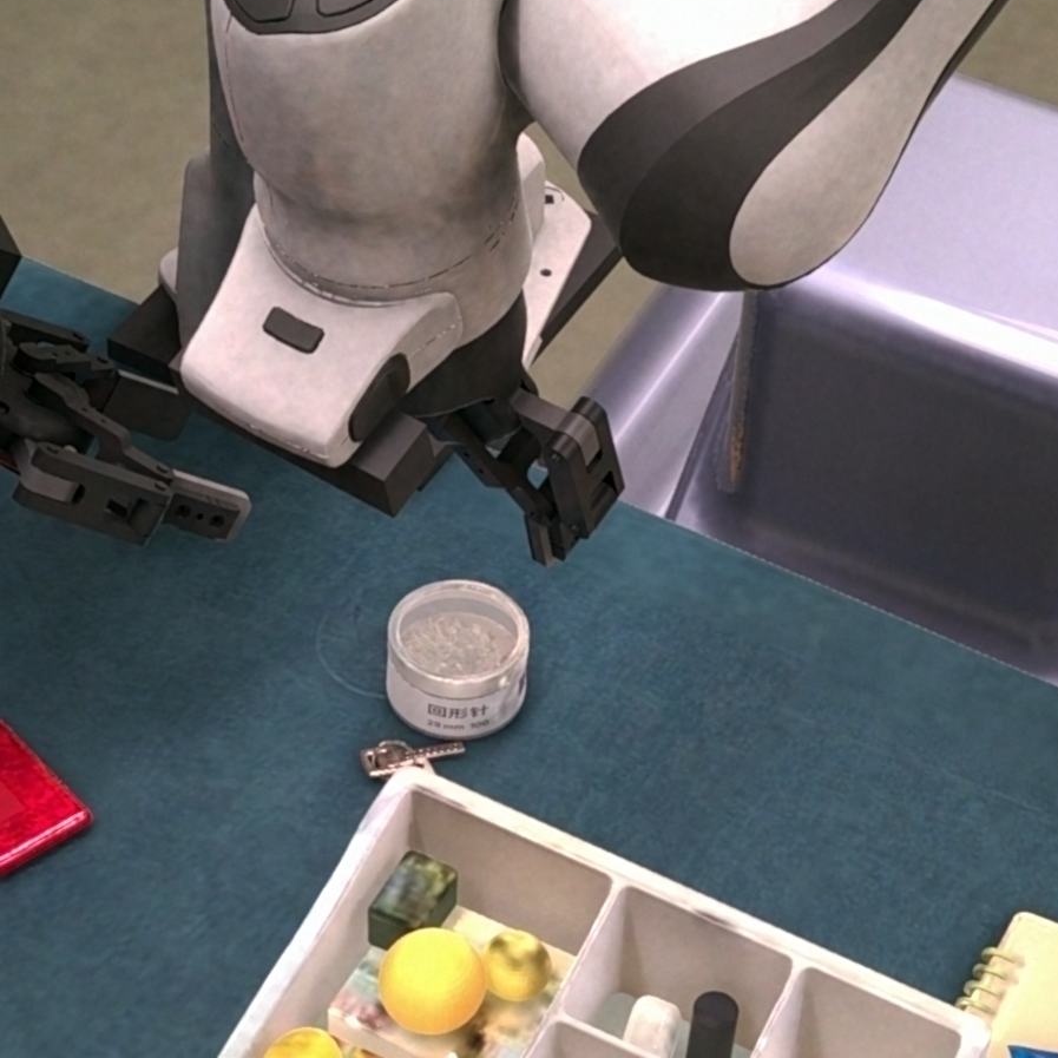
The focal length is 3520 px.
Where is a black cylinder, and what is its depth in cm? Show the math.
Location: (709, 1039)
Edge pixels: (690, 1022), (735, 1029)
Size in pixels = √((735 - 690)² + (1029 - 1022)²) = 46 px
True size ≈ 1.5 cm
Distance from the camera = focal length · true size / size in pixels = 3520 · 1.5 / 46 = 114.8 cm
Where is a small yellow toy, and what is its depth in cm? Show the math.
Location: (507, 955)
Edge pixels: (509, 930), (524, 1000)
Size in pixels = √((524 - 509)² + (1000 - 930)²) = 72 px
True size ≈ 2.3 cm
Distance from the camera = focal length · true size / size in pixels = 3520 · 2.3 / 72 = 112.4 cm
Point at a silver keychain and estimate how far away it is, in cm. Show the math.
Location: (389, 766)
Edge pixels: (362, 763), (464, 750)
Size in pixels = √((464 - 362)² + (763 - 750)²) = 103 px
True size ≈ 4.4 cm
Distance from the camera = focal length · true size / size in pixels = 3520 · 4.4 / 103 = 150.4 cm
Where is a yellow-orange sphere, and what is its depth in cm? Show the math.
Location: (420, 990)
Edge pixels: (378, 981), (485, 981)
Size in pixels = 485 - 378 = 107 px
True size ≈ 3.4 cm
Distance from the camera = focal length · true size / size in pixels = 3520 · 3.4 / 107 = 111.9 cm
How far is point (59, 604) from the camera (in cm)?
153.7
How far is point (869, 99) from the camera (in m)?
1.066
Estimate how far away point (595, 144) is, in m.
1.081
